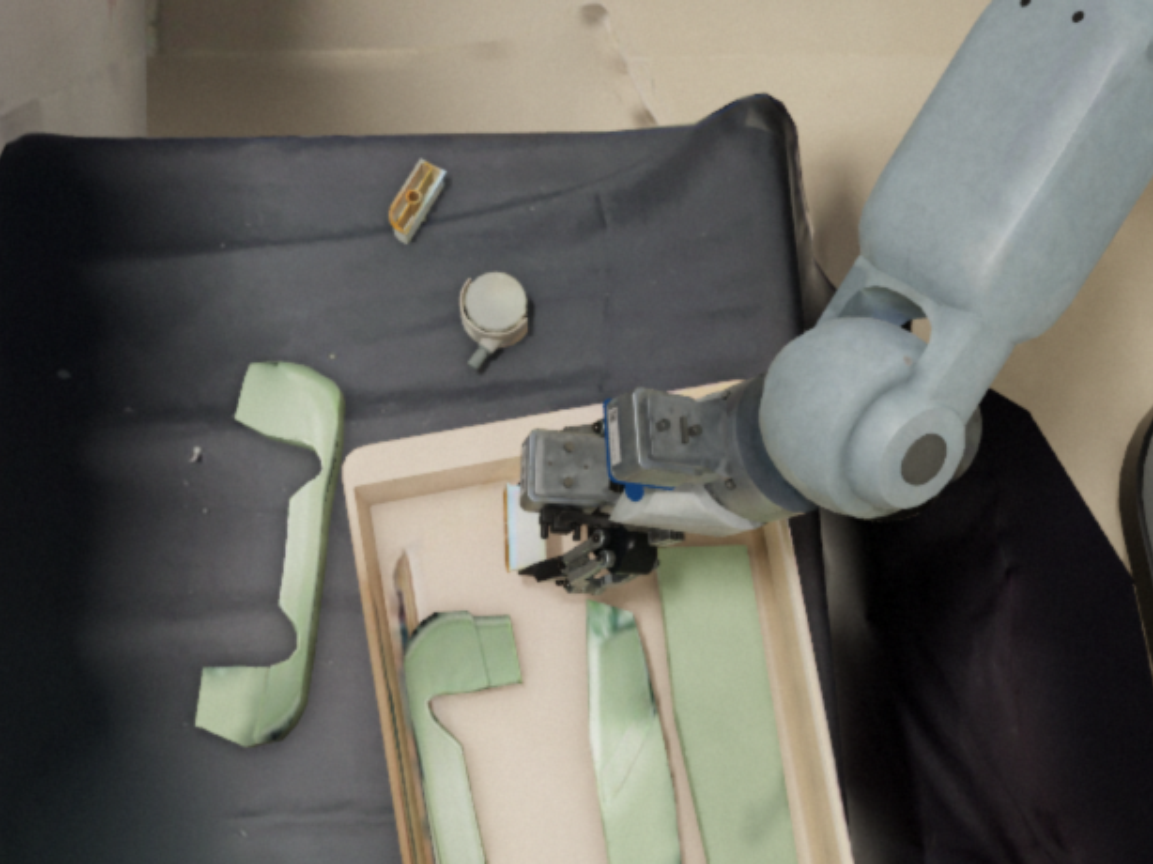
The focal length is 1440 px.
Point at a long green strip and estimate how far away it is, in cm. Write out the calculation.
Location: (620, 667)
Endpoints: (591, 756), (664, 746)
Size in the image = sqrt((664 - 591)**2 + (756 - 746)**2) = 74 px
Physical size ~ 4.8 cm
Distance = focal length * physical size / size in the image = 1440 * 4.8 / 74 = 93.4 cm
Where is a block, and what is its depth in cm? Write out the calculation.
Location: (427, 185)
Endpoints: (394, 233), (435, 166)
Size in the image = sqrt((435 - 394)**2 + (233 - 166)**2) = 79 px
Physical size ~ 5.9 cm
Distance = focal length * physical size / size in the image = 1440 * 5.9 / 79 = 107.5 cm
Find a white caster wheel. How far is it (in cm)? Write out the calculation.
Location: (502, 325)
Endpoints: (490, 272), (496, 348)
Size in the image = sqrt((496 - 490)**2 + (348 - 272)**2) = 76 px
Physical size ~ 5.3 cm
Distance = focal length * physical size / size in the image = 1440 * 5.3 / 76 = 100.4 cm
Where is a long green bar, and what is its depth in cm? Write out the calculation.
Location: (735, 750)
Endpoints: (678, 733), (775, 717)
Size in the image = sqrt((775 - 678)**2 + (733 - 717)**2) = 98 px
Physical size ~ 6.7 cm
Distance = focal length * physical size / size in the image = 1440 * 6.7 / 98 = 98.4 cm
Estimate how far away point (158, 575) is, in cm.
96.5
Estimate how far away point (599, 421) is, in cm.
84.3
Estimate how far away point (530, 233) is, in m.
1.06
